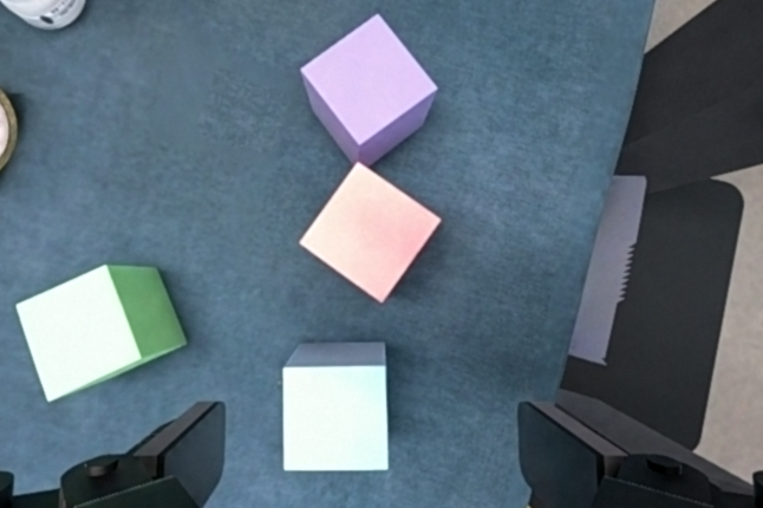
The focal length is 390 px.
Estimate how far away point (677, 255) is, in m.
0.88
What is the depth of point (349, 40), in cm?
27.7
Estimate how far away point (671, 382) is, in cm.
86.1
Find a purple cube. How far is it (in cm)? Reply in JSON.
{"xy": [392, 92], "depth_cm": 27.4}
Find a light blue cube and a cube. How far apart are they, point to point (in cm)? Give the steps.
Light blue cube: pixel (323, 411), depth ~ 25.9 cm
Cube: pixel (373, 214), depth ~ 26.9 cm
Difference across the image ~ 13.6 cm
Depth difference = 26.9 - 25.9 = 1.0 cm
Distance = sqrt(difference across the image**2 + depth difference**2) = sqrt(13.6**2 + 1.0**2) = 13.6 cm
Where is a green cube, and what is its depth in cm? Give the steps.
Position in the image: (63, 331)
Opposite edges: (79, 277), (118, 374)
Apparent size = sqrt((118 - 79)**2 + (374 - 277)**2) = 105 px
Actual size ~ 7.5 cm
Distance = focal length * actual size / apparent size = 390 * 7.5 / 105 = 27.9 cm
